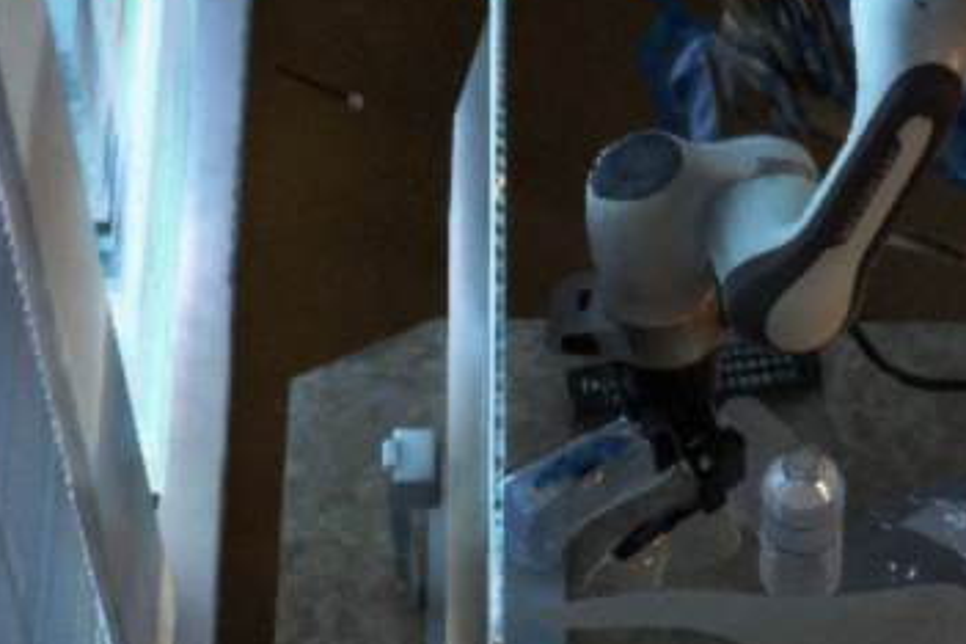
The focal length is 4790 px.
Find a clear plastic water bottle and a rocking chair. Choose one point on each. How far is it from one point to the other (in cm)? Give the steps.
Clear plastic water bottle: at (802, 568), depth ~ 373.3 cm
Rocking chair: at (791, 116), depth ~ 425.2 cm
Offset in the image plane ~ 39.3 cm
Depth offset = 425.2 - 373.3 = 51.9 cm
Straight-line distance = sqrt(offset in the image plane**2 + depth offset**2) = sqrt(39.3**2 + 51.9**2) = 65.1 cm
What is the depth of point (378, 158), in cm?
468.7
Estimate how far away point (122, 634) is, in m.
3.59
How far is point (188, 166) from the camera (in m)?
4.09
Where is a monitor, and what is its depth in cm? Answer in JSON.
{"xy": [496, 593], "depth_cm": 330.4}
